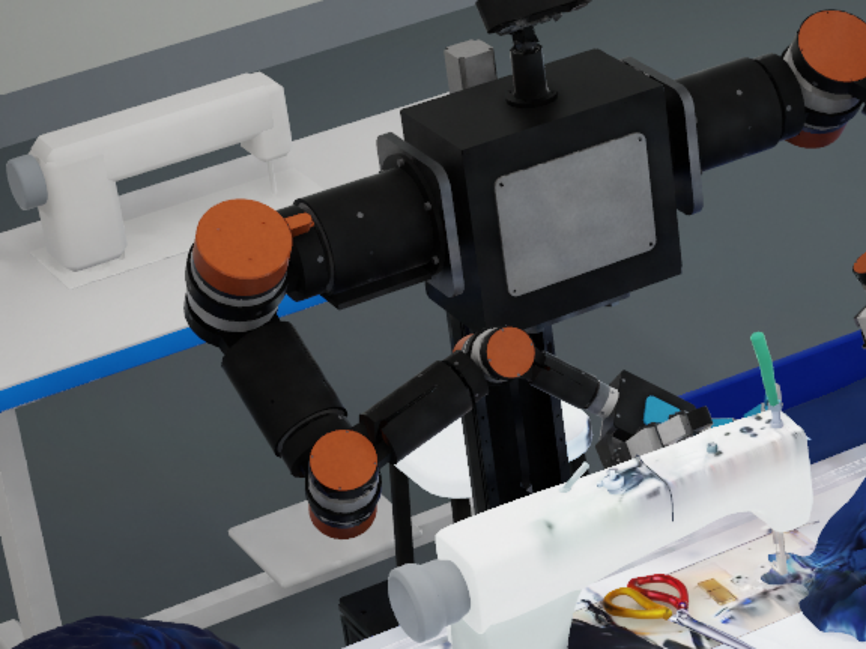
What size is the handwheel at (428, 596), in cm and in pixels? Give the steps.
Physical size ≈ 8.0 cm
Endpoints: (417, 565), (441, 629)
Apparent size = √((441 − 417)² + (629 − 565)²) = 68 px
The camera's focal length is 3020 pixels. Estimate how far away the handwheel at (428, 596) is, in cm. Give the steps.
Distance from the camera = focal length × physical size / apparent size = 3020 × 8.0 / 68 = 355.3 cm
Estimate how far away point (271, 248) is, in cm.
380.3
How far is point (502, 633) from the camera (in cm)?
352.7
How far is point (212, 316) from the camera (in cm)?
385.7
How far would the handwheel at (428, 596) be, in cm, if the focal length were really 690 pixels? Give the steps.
Distance from the camera = focal length × physical size / apparent size = 690 × 8.0 / 68 = 81.2 cm
